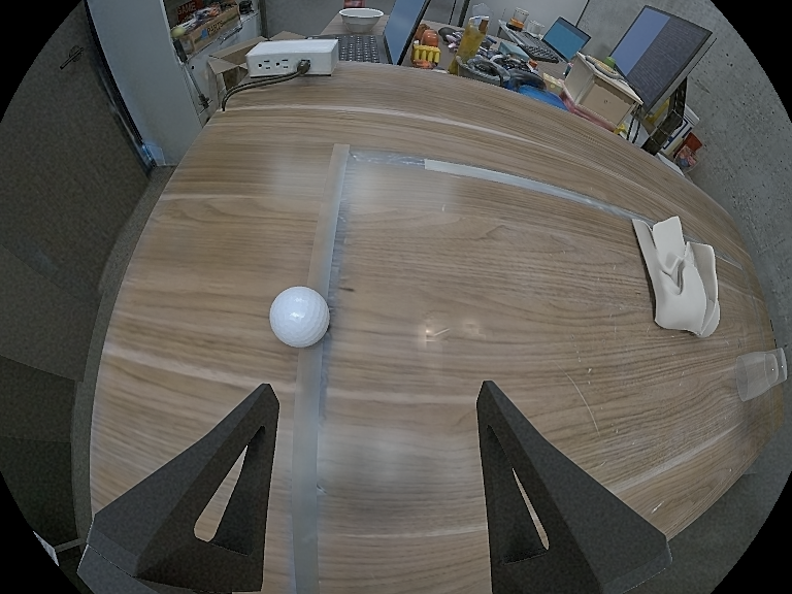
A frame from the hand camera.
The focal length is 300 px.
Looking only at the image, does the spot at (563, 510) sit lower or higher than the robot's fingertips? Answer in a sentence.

In the image, the spot at (563, 510) appears lower than the robot's fingertips.

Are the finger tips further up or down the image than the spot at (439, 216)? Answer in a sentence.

The finger tips are further down in the image.

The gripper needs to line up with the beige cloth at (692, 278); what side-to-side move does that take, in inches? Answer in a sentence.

In the left-right direction, the beige cloth at (692, 278) is displaced from the claw by 15.6 in to the right.

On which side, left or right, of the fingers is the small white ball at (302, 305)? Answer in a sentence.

The small white ball at (302, 305) lies to the gripper's left.

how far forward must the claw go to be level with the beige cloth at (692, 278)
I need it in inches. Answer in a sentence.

Depth-wise, along the approach, the beige cloth at (692, 278) lies in front of the fingers by 6.2 in.

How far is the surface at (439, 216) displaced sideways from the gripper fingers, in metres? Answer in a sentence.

I need to move sideways to line up with the surface at (439, 216), and the move is 0.050 m to the right.

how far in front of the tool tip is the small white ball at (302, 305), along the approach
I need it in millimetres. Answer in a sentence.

Measured along the approach axis, the fingertips are short of the small white ball at (302, 305) by 85 mm.

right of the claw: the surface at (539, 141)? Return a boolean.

True

